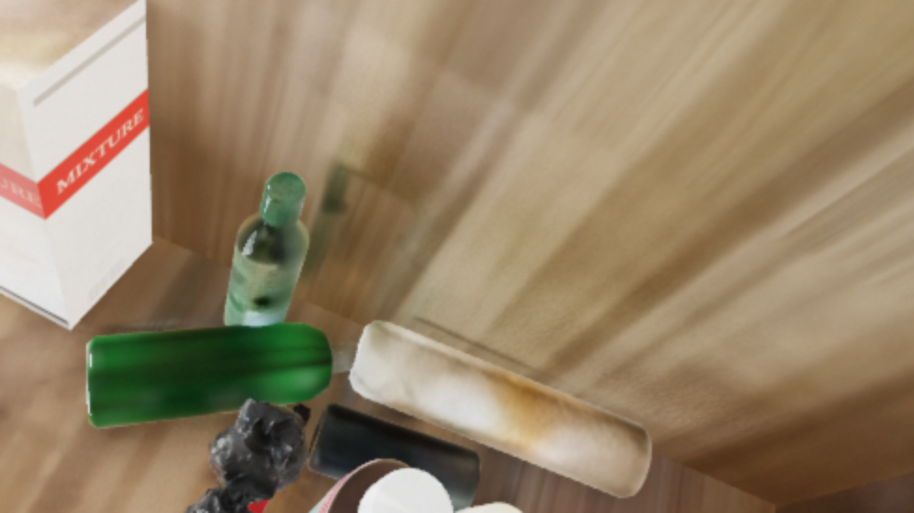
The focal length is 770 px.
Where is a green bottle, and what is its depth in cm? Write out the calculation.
Location: (191, 377)
Edges: (86, 383), (355, 360)
Apparent size = √((355 − 86)² + (383 − 360)²) = 270 px
Actual size ≈ 13.5 cm
Depth = focal length × actual size / apparent size = 770 × 13.5 / 270 = 38.5 cm
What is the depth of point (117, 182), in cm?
36.0
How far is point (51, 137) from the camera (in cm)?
28.8
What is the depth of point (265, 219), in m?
0.334
